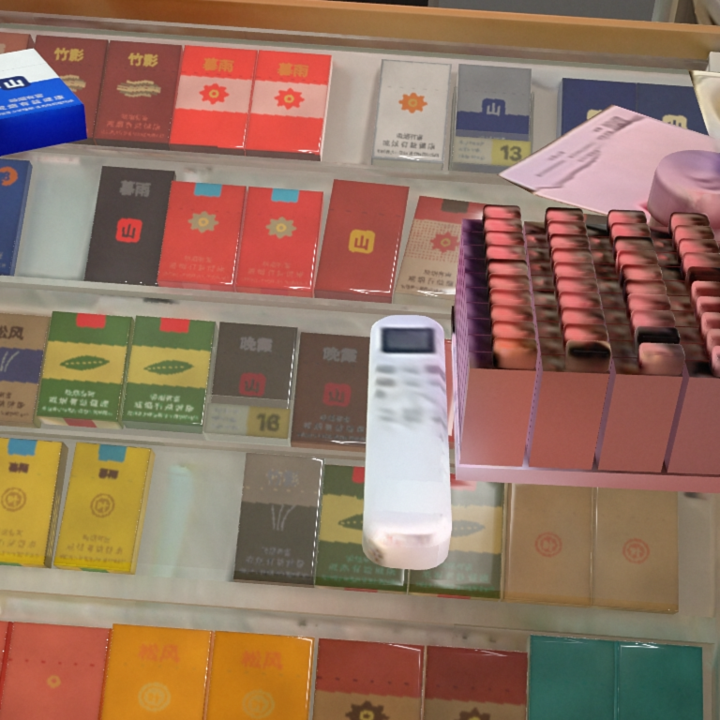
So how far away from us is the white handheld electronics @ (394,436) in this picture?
19.6 inches
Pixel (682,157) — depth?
22.8 inches
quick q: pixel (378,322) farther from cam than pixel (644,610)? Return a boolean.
false
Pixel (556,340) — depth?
19.1 inches
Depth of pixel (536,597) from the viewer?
32.2 inches
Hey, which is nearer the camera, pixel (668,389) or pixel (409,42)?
pixel (668,389)
